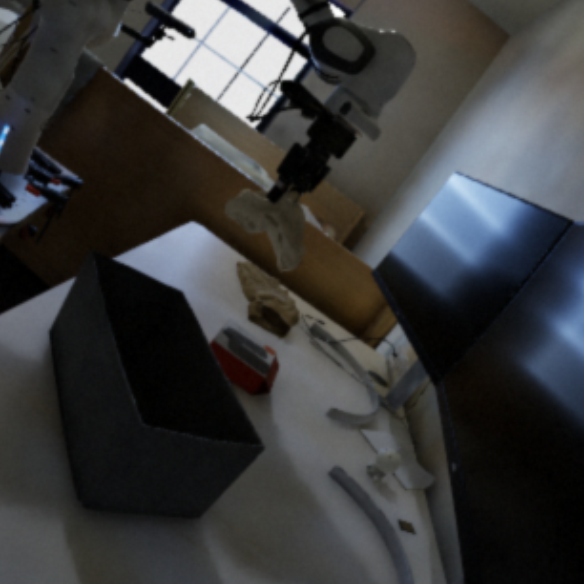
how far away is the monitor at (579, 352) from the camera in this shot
18.9 inches
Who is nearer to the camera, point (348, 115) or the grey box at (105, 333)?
the grey box at (105, 333)
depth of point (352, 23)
30.1 inches
